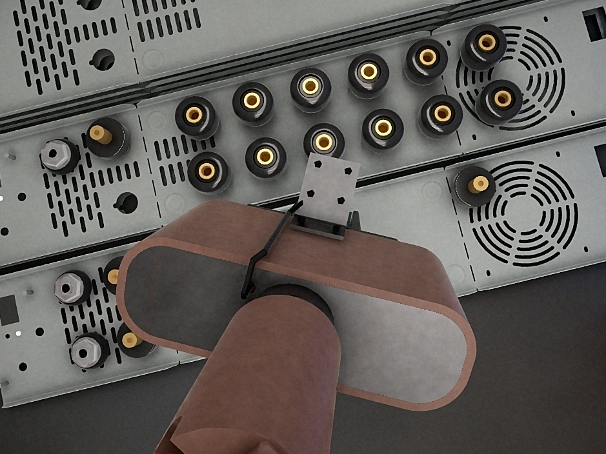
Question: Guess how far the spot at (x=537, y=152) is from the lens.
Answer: About 17.5 inches.

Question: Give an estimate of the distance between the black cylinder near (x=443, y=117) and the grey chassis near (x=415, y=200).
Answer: About 2.8 inches.

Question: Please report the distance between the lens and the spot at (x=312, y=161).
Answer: About 11.3 inches.

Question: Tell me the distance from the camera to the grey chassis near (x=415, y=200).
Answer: About 17.6 inches.

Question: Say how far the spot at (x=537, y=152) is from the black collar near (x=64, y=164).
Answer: About 15.0 inches.

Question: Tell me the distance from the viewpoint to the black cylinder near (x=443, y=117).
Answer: About 16.2 inches.

